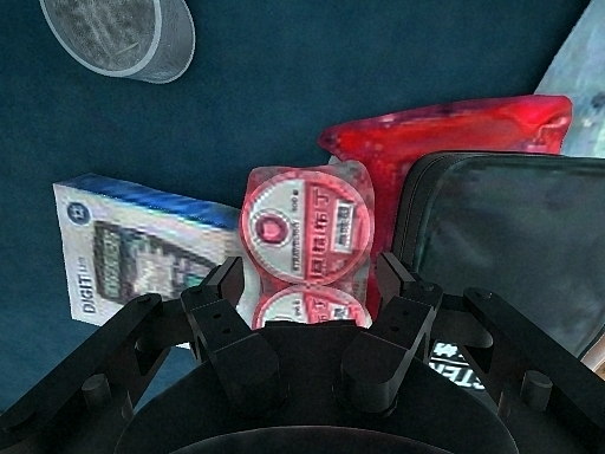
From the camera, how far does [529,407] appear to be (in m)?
0.063

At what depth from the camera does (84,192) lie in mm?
174

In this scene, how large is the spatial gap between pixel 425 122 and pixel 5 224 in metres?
0.347

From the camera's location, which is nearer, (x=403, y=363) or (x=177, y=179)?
(x=403, y=363)

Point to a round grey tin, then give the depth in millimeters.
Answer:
[182, 23], 147 millimeters

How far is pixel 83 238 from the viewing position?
0.189 meters

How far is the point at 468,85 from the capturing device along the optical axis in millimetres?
166

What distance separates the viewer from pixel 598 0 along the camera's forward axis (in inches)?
5.40

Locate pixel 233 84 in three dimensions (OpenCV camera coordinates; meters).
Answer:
(-0.046, -0.095, 0.173)

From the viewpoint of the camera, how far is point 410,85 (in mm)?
167

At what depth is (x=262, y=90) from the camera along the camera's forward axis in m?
0.173

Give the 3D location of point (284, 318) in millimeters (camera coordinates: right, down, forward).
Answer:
(-12, 60, 172)

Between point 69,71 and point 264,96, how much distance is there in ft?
0.434

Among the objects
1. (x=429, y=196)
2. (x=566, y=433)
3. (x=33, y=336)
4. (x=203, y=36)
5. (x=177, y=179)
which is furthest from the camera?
(x=33, y=336)

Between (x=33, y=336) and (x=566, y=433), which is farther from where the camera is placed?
(x=33, y=336)

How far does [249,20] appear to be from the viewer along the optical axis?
0.520 ft

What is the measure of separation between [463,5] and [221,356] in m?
0.214

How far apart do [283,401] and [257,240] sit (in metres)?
0.100
